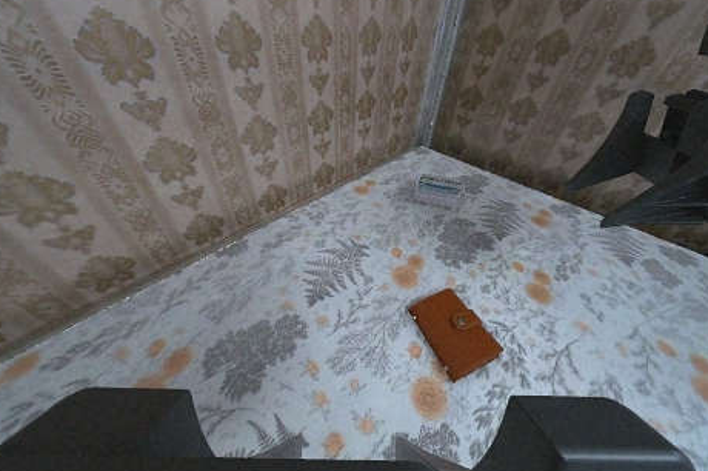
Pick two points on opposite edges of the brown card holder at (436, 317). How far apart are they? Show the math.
Physical size: about 7.9 cm
Edges: (431, 346), (478, 317)
Size in pixels = sqrt((478 - 431)^2 + (346 - 317)^2) = 55 px
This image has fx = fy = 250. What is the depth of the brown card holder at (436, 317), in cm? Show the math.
Depth = focal length * physical size / size in pixels = 250 * 7.9 / 55 = 35.9 cm
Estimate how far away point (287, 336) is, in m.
0.339
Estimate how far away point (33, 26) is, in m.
0.233
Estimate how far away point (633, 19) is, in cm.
46.7
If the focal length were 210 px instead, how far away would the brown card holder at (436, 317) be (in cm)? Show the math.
Depth = focal length * physical size / size in pixels = 210 * 7.9 / 55 = 30.2 cm
